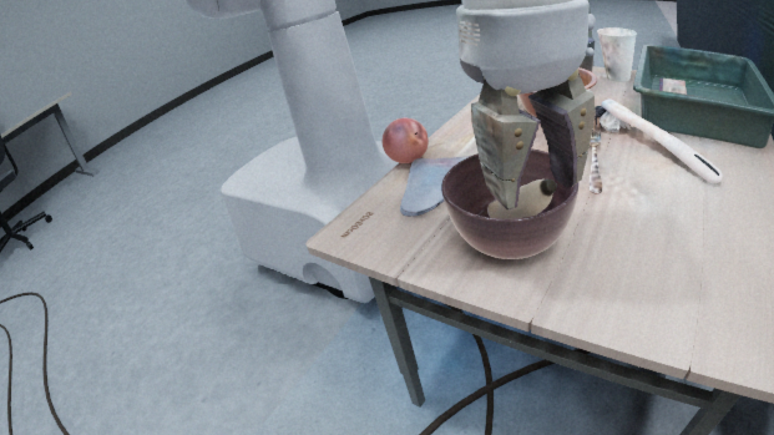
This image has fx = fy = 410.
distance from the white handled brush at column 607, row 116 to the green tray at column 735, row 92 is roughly 398 mm
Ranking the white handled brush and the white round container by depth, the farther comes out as the white round container.
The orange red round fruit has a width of 70 mm.
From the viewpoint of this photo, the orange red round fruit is 592 mm away.
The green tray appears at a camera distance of 580 mm.
